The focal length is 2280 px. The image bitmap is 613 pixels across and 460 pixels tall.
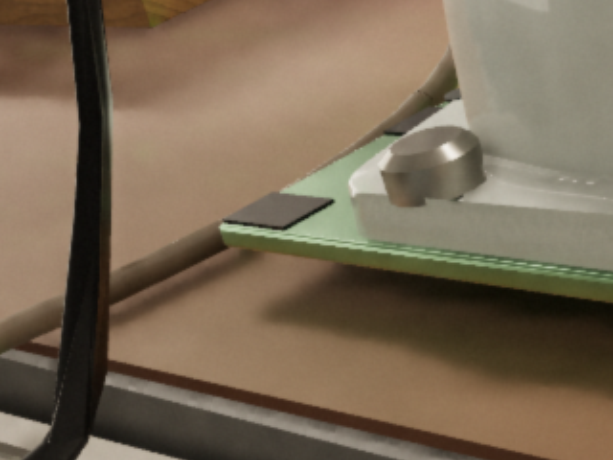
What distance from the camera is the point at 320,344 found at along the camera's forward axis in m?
0.380

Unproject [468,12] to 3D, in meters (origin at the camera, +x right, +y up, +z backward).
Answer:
(0.025, 0.034, -0.354)

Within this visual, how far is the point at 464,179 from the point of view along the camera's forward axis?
1.181 ft

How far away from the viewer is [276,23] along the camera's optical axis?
23.63 inches

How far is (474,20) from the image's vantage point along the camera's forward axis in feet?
1.157

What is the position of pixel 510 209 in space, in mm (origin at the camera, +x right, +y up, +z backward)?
(31, 3, -345)

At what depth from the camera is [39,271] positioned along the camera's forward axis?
46.2 cm

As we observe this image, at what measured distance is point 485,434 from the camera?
32.9 centimetres

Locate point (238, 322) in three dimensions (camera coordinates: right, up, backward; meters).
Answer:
(-0.012, -0.016, -0.400)

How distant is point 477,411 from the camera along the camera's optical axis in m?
0.337

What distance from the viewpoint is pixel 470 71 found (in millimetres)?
359

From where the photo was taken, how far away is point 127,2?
0.642m
